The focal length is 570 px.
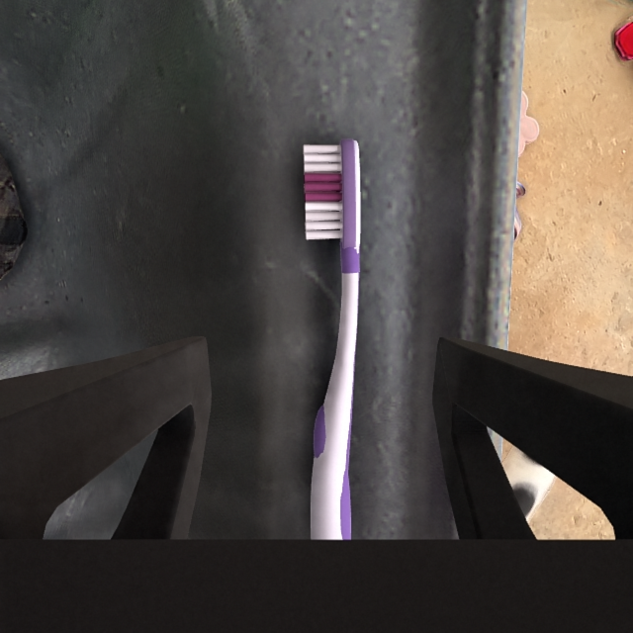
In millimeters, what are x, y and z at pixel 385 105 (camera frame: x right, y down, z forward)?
(20, -61, 164)

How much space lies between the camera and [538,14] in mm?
1254

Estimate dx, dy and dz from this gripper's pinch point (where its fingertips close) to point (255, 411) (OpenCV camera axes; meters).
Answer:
(-0.020, 0.021, 0.073)

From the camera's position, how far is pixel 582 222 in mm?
1353

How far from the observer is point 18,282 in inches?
12.34

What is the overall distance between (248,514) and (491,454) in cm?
11.8

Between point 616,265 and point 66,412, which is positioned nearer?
point 66,412

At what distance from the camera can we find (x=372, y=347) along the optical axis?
17.4cm

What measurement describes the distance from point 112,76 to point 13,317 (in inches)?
6.00

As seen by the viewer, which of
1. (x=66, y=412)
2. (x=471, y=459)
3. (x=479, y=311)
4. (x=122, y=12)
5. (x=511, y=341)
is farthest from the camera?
(x=511, y=341)

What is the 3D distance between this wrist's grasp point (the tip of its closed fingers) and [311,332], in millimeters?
63

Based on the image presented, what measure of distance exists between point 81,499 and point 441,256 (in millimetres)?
202

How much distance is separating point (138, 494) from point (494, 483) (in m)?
0.06

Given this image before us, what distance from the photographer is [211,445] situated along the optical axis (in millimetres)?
201

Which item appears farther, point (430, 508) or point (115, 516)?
point (115, 516)

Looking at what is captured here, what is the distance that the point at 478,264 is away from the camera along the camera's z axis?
0.514 ft

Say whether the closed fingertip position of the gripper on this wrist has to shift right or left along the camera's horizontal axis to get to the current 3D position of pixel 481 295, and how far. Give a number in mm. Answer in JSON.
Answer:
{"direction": "right", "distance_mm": 44}

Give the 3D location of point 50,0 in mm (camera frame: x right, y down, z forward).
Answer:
(-112, -133, 240)

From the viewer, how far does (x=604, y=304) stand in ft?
4.60

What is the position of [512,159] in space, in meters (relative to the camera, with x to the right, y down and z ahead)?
(0.052, -0.042, 0.152)

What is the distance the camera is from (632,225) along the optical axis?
1391 mm

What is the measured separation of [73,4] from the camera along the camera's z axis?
0.789 feet

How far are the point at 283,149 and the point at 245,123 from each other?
0.01m

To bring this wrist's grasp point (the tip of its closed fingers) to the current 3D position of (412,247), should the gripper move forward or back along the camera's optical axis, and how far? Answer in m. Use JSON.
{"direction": "forward", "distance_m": 0.061}

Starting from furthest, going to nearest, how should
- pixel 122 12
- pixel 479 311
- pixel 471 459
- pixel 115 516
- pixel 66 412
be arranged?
pixel 115 516, pixel 122 12, pixel 479 311, pixel 471 459, pixel 66 412

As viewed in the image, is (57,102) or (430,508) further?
(57,102)

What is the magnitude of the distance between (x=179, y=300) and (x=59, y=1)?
5.66 inches
